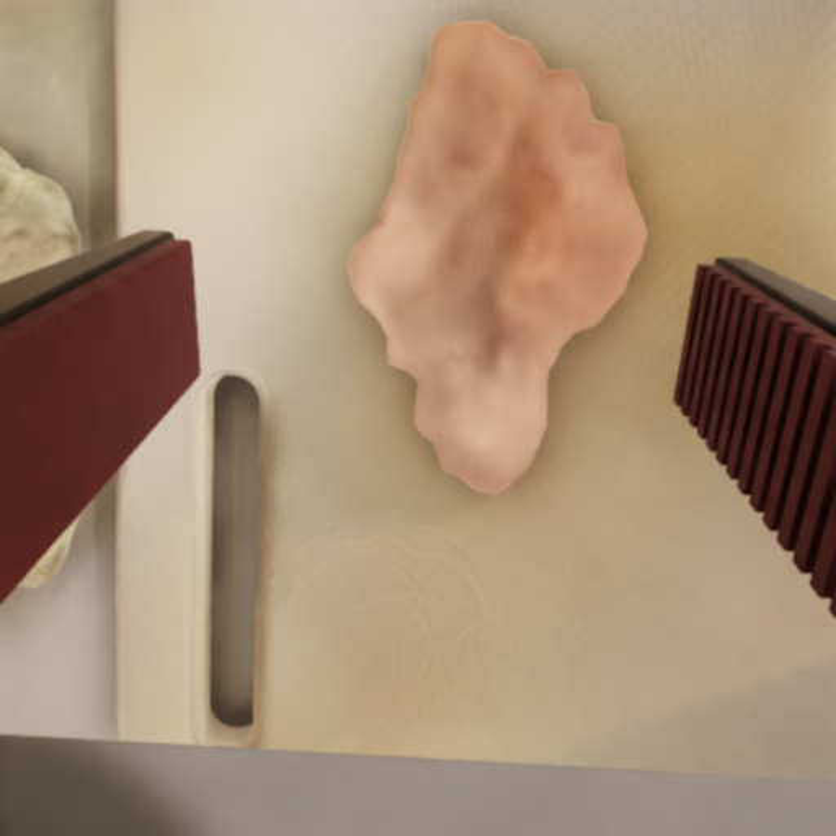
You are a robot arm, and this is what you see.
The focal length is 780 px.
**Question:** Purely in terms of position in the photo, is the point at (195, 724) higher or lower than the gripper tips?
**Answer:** Lower.

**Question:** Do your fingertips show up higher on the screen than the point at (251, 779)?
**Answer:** Yes.

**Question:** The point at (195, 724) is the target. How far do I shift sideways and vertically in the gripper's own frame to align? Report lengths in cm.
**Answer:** 6.1 cm left, 11.5 cm down.

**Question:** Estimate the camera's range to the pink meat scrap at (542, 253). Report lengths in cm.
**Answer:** 16.7 cm.

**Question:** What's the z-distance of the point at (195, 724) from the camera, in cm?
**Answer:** 19.8 cm.

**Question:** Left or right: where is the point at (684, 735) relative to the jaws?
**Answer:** Right.

